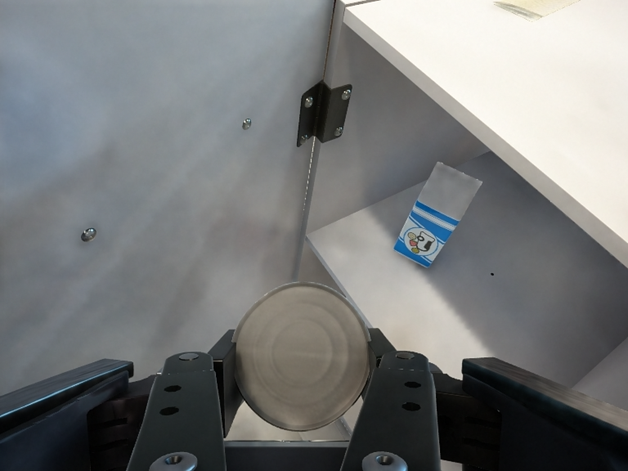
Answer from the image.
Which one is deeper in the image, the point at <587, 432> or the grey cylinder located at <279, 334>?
grey cylinder located at <279, 334>
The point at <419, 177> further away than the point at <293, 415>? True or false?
True
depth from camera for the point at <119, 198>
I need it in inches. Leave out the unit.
6.8
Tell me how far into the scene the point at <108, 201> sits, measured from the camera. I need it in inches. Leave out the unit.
6.6
